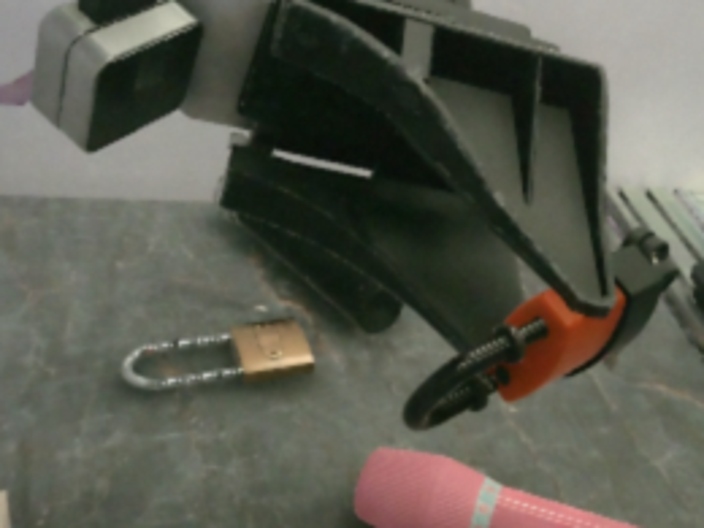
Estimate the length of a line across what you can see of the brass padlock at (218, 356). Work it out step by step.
Real size ≈ 11.5 cm
Endpoints: (121, 371), (308, 344)
Size in pixels = √((308 − 121)² + (371 − 344)²) = 189 px
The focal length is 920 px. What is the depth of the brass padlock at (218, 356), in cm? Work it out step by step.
Depth = focal length × real size ÷ size in pixels = 920 × 11.5 ÷ 189 = 56.0 cm
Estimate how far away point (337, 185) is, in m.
0.310
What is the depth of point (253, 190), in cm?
30.2
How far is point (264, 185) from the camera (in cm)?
29.9
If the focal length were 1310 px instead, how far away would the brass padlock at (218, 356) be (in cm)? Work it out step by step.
Depth = focal length × real size ÷ size in pixels = 1310 × 11.5 ÷ 189 = 79.7 cm
